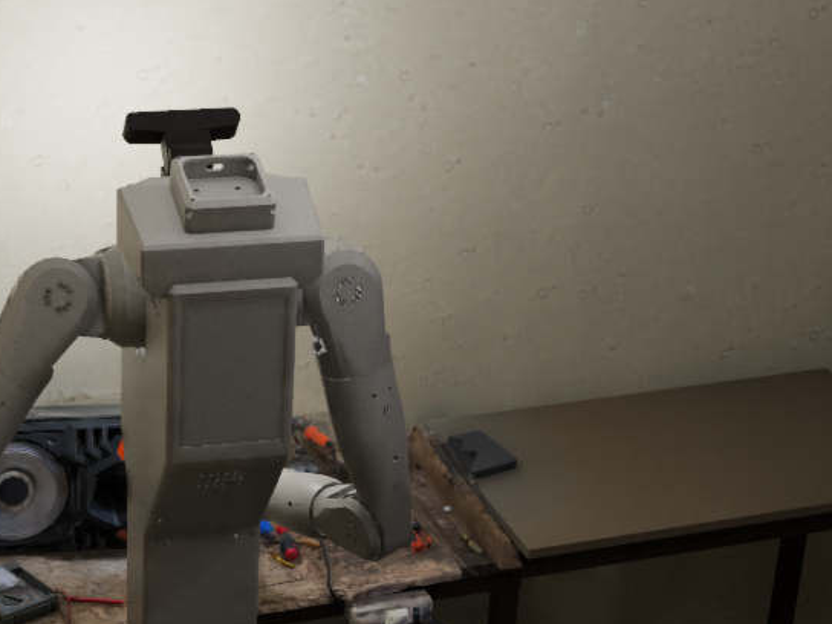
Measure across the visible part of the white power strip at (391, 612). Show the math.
Real size ≈ 16.4 cm
Endpoints: (344, 618), (432, 607)
Size in pixels = √((432 - 344)² + (618 - 607)²) = 89 px
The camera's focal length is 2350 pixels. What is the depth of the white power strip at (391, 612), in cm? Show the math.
Distance = focal length × real size / size in pixels = 2350 × 16.4 / 89 = 433.0 cm
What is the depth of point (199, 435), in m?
3.361
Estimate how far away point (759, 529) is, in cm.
459.5
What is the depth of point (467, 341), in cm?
476.4
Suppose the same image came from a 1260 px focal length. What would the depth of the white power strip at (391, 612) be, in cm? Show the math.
Distance = focal length × real size / size in pixels = 1260 × 16.4 / 89 = 232.2 cm
